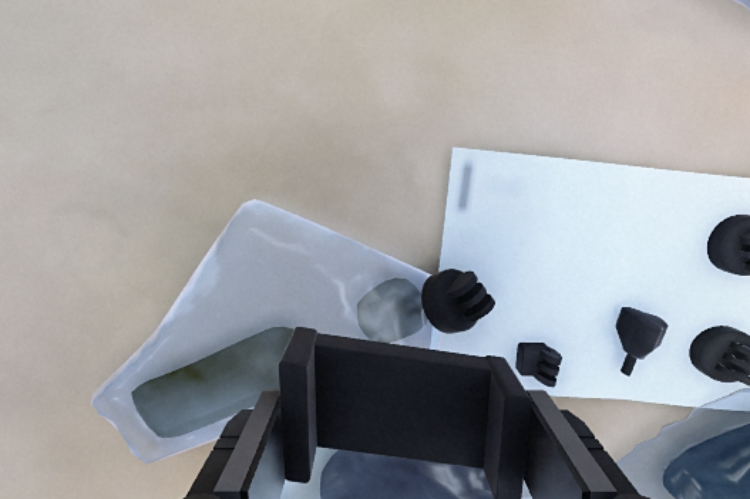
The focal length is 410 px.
Check whether the small black thumb screw sits less than 28 cm away from the jaw tips.
Options: No | Yes

Yes

How far does the hand have to reach forward to get level with the small black mount seen at column 531, row 366?
Options: 2 cm | 7 cm | 13 cm | 4 cm

7 cm

Which way should you move, and how far in each direction, so you point directly at the round black knob seen at column 749, row 239?
Options: 15 cm to the right and 4 cm down | 15 cm to the left and 4 cm up | 15 cm to the right and 4 cm up | 15 cm to the left and 4 cm down

15 cm to the right and 4 cm up

How far ahead along the tool axis is the round black knob seen at column 749, row 239 from the TCP?
Options: 3 cm | 7 cm

7 cm

Left/right offset of the small black mount seen at column 531, row 366 with respect to the end effector?
Options: 6 cm to the right | 6 cm to the left

6 cm to the right

